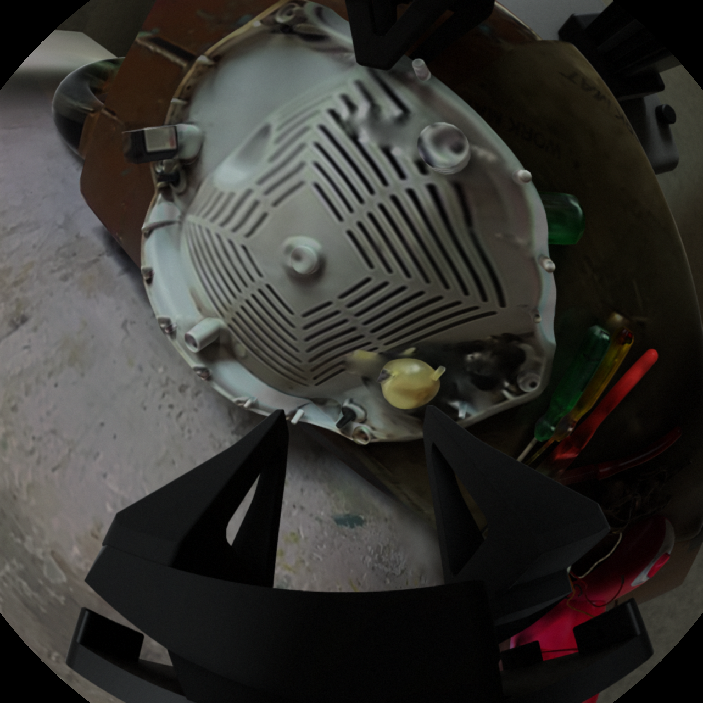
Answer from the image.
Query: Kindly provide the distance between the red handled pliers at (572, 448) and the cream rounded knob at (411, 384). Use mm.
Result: Best guess: 175mm.
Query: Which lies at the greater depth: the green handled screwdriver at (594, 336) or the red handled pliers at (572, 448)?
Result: The farther one is the red handled pliers.
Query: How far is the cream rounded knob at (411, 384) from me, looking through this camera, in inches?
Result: About 7.3in.
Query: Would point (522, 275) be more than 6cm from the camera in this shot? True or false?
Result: True
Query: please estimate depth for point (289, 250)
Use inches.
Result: 5.9in.
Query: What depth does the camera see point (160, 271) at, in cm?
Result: 19.2cm, roughly.
